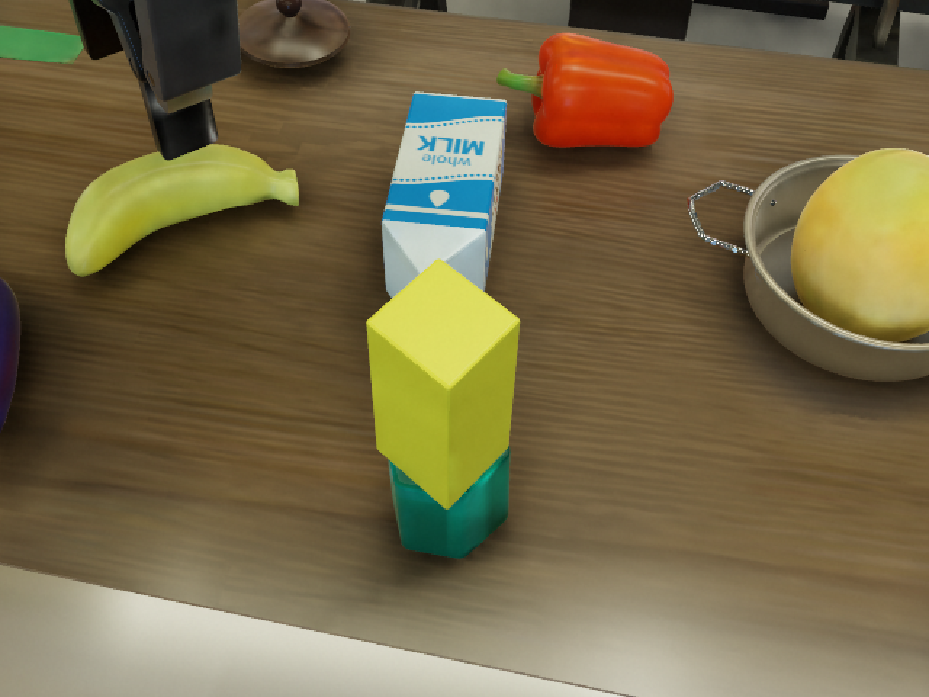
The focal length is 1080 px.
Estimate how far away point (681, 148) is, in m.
0.483
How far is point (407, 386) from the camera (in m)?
0.288
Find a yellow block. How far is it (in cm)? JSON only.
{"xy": [431, 359], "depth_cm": 27.7}
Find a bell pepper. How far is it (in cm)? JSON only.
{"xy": [614, 113], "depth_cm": 45.7}
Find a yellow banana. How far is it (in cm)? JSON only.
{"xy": [196, 177], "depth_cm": 43.0}
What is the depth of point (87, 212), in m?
0.416
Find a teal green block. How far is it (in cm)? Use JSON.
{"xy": [491, 494], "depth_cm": 33.7}
